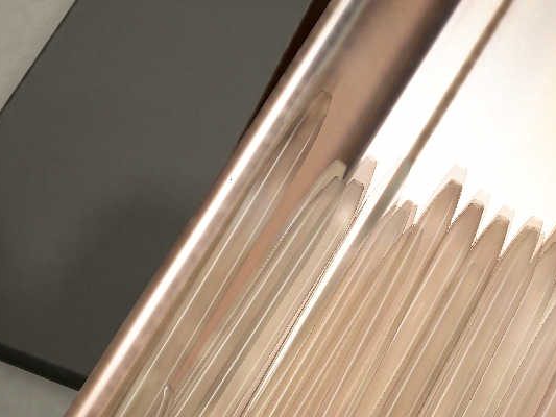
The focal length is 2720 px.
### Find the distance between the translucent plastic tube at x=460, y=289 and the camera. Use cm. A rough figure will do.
70 cm

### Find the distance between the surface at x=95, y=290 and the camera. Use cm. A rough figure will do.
103 cm

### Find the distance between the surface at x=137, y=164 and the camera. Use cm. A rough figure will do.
106 cm

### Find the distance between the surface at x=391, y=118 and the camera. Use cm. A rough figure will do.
78 cm

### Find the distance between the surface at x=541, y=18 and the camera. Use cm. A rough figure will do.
78 cm

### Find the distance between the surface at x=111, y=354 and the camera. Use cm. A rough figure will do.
74 cm

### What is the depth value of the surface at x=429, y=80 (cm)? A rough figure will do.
78 cm

